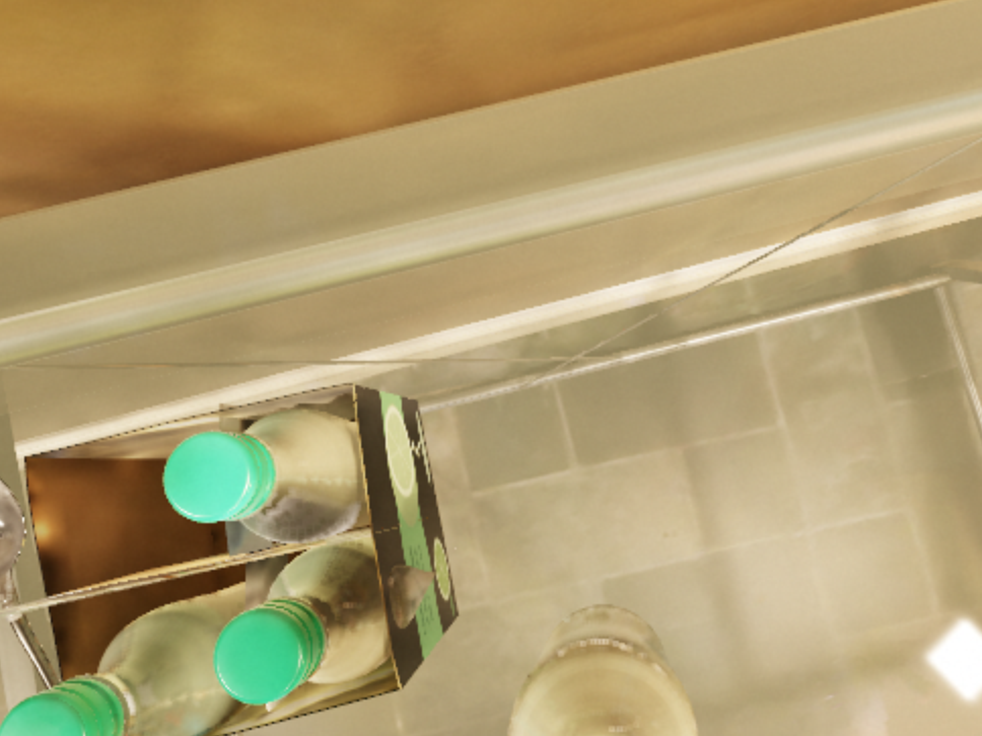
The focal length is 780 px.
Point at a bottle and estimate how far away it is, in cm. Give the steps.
Pixel: (629, 694)
Edge pixels: (517, 695), (685, 692)
Apparent span = √((685 - 517)² + (695 - 692)²) = 168 px
Actual span ≈ 4.2 cm
Depth = focal length · actual span / apparent span = 780 · 4.2 / 168 = 19.5 cm
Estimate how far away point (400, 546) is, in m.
0.298
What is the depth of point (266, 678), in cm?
20.9
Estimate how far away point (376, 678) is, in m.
0.287
